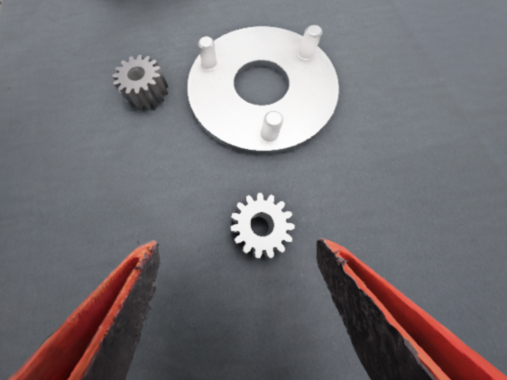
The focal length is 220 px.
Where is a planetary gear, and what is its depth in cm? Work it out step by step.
Location: (253, 241)
Opposite edges: (245, 203), (283, 252)
Span in the image = √((283 − 245)² + (252 − 203)²) = 62 px
Real span ≈ 4.1 cm
Depth = focal length × real span ÷ span in the image = 220 × 4.1 ÷ 62 = 14.5 cm
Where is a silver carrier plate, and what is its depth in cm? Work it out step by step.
Location: (211, 88)
Opposite edges: (187, 91), (339, 88)
Span in the image = √((339 − 187)² + (91 − 88)²) = 152 px
Real span ≈ 13.6 cm
Depth = focal length × real span ÷ span in the image = 220 × 13.6 ÷ 152 = 19.7 cm
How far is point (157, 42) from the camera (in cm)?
24.0
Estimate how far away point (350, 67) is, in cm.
21.6
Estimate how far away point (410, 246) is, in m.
0.161
